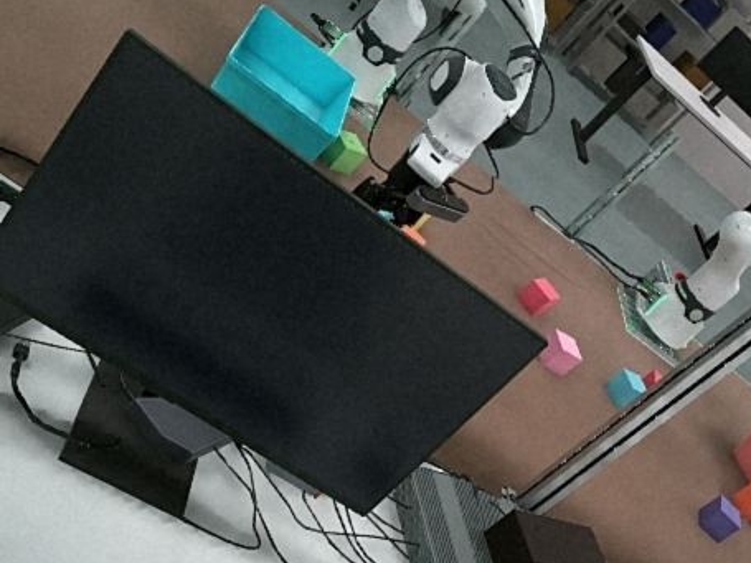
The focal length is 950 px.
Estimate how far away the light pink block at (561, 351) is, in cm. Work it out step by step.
True span ≈ 8.3 cm
Endpoints: (551, 370), (570, 337)
Span in the image = √((570 - 551)² + (370 - 337)²) = 38 px
Distance = focal length · true span / span in the image = 950 · 8.3 / 38 = 207.5 cm
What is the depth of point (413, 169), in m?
1.463
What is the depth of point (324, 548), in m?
1.202
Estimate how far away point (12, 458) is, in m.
0.982
